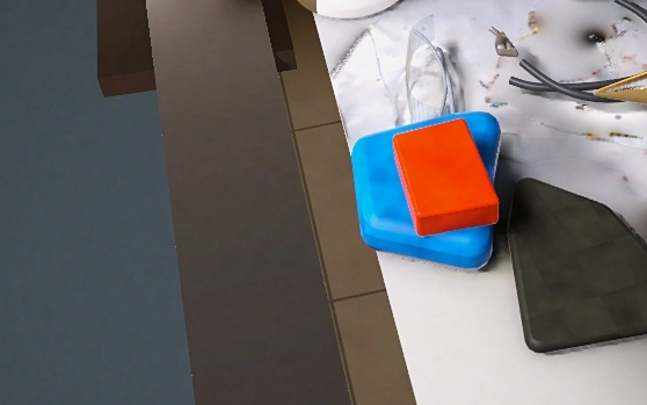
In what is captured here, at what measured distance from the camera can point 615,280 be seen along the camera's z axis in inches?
36.35

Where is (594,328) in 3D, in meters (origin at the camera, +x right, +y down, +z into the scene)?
(0.211, 0.098, 0.896)

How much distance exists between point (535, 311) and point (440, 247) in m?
0.093

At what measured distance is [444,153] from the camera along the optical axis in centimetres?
95.8

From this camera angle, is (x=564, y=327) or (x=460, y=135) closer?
(x=564, y=327)

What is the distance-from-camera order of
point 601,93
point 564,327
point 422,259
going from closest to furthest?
point 564,327 < point 422,259 < point 601,93

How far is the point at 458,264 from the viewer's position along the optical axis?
0.949 m

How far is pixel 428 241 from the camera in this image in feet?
3.100

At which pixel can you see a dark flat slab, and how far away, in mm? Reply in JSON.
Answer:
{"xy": [571, 237], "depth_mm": 956}

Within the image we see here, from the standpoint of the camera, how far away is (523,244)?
0.957 m

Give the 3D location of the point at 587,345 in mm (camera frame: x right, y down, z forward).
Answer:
(206, 111, 899)

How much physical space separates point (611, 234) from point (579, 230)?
2.7 cm

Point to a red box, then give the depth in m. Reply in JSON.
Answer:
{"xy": [428, 181], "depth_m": 0.941}

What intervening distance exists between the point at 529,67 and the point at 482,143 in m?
0.111

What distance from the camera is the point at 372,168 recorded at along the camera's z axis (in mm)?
994

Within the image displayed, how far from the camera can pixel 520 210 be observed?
3.216 feet

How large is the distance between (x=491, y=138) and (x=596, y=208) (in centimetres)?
10.9

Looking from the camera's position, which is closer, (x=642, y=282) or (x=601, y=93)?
(x=642, y=282)

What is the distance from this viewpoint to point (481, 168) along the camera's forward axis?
37.14 inches
